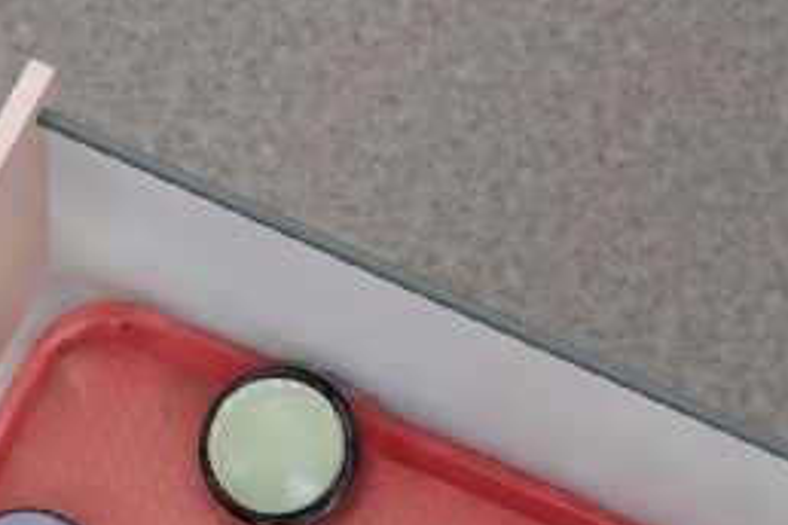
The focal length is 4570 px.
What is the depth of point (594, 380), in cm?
227.9
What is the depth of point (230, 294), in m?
2.41
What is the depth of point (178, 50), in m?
3.34
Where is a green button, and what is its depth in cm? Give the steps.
Pixel: (276, 477)
Endpoints: (199, 448), (359, 448)
Apparent size = 359 − 199 = 160 px
True size ≈ 8.7 cm
Depth = focal length × true size / apparent size = 4570 × 8.7 / 160 = 248.5 cm
